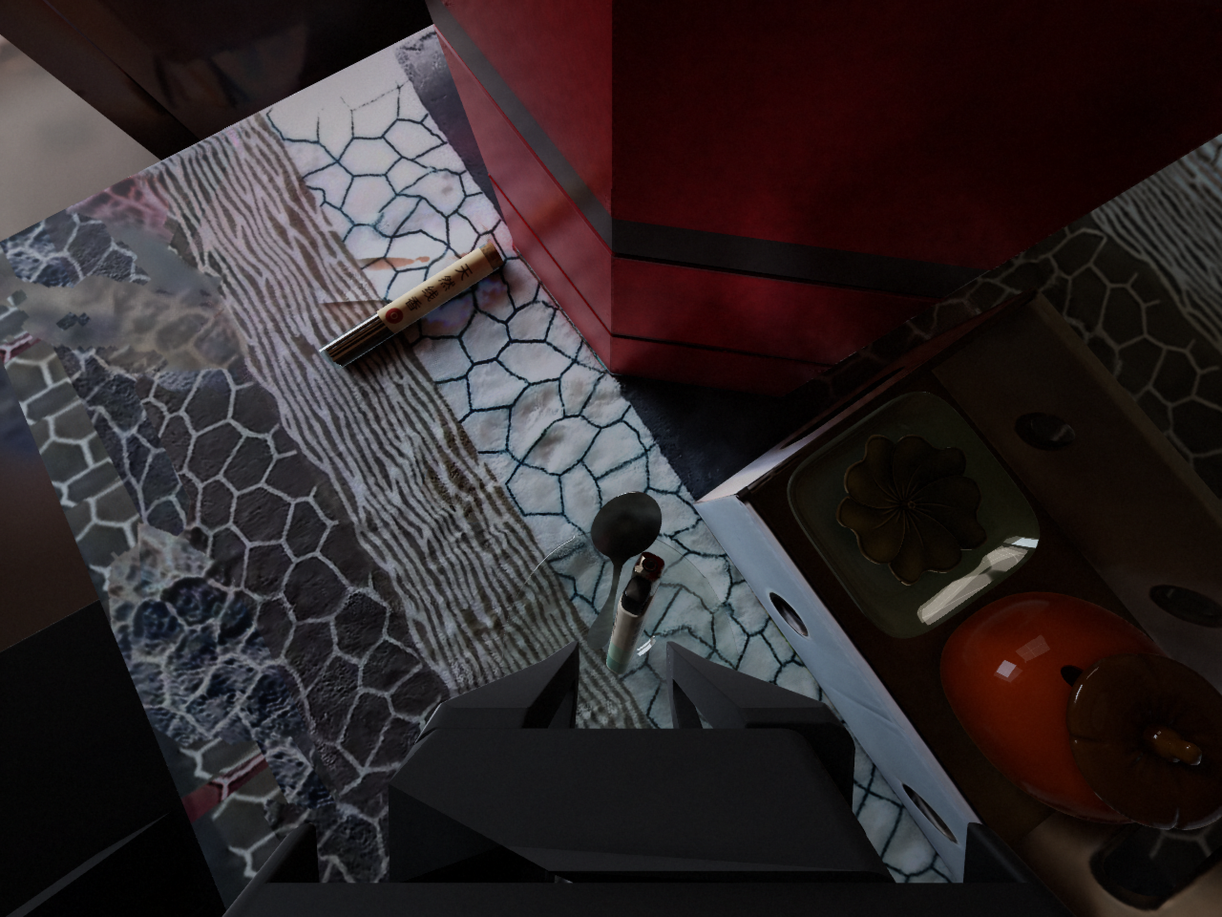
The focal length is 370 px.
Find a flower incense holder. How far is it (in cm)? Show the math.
Location: (933, 514)
Edge pixels: (879, 434), (937, 571)
Apparent span = sqrt((937 - 879)^2 + (571 - 434)^2) = 149 px
Physical span: about 8.0 cm
Distance from the camera = focal length * physical span / apparent span = 370 * 8.0 / 149 = 19.9 cm
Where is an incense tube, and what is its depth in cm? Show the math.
Location: (399, 311)
Edge pixels: (325, 361), (492, 255)
Apparent span = sqrt((492 - 325)^2 + (361 - 255)^2) = 198 px
Physical span: about 11.7 cm
Distance from the camera = focal length * physical span / apparent span = 370 * 11.7 / 198 = 21.9 cm
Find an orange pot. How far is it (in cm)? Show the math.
Location: (1003, 685)
Edge pixels: (1026, 792), (1068, 595)
Apparent span = sqrt((1068 - 1026)^2 + (792 - 595)^2) = 201 px
Physical span: about 9.3 cm
Distance from the camera = focal length * physical span / apparent span = 370 * 9.3 / 201 = 17.1 cm
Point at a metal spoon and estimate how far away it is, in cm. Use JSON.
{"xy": [642, 522], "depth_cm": 14.4}
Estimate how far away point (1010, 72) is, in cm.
6.1
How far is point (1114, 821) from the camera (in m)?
0.158
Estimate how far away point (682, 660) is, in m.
0.114
